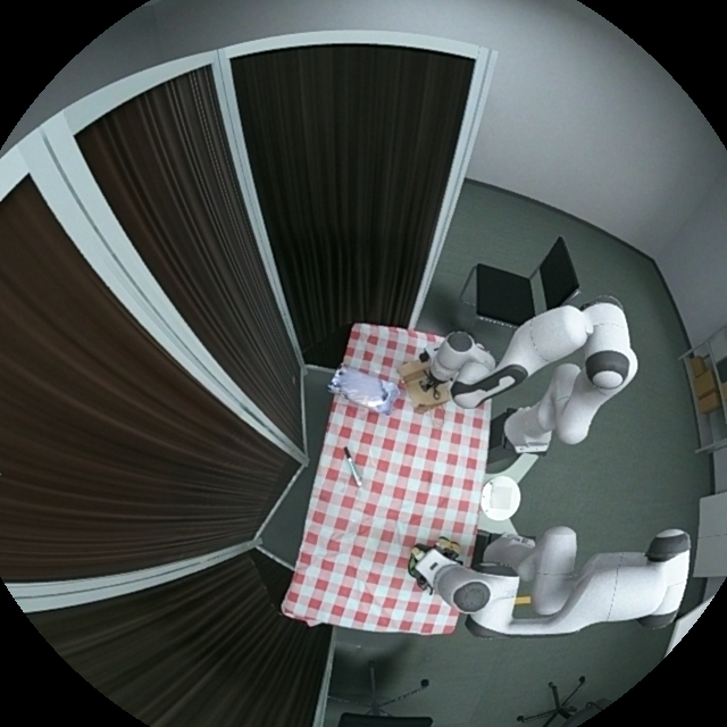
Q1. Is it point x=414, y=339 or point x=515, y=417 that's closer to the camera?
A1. point x=515, y=417

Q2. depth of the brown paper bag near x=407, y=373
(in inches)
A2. around 44.3 inches

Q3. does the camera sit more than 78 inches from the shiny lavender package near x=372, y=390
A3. nope

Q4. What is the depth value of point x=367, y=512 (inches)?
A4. around 35.7 inches

